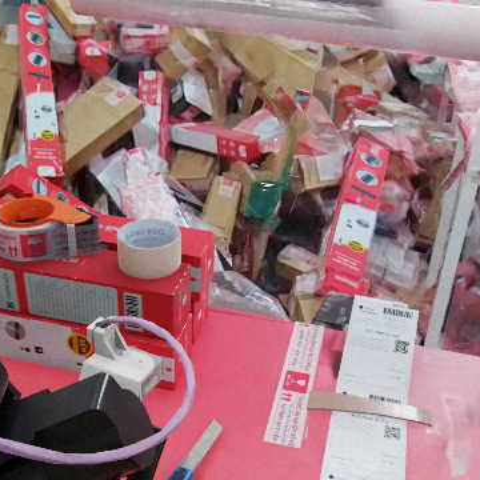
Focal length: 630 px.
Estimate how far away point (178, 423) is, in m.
0.43
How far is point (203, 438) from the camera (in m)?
0.79
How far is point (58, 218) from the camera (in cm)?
85.5
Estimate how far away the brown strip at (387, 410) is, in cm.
87.4
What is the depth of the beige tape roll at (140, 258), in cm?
82.7
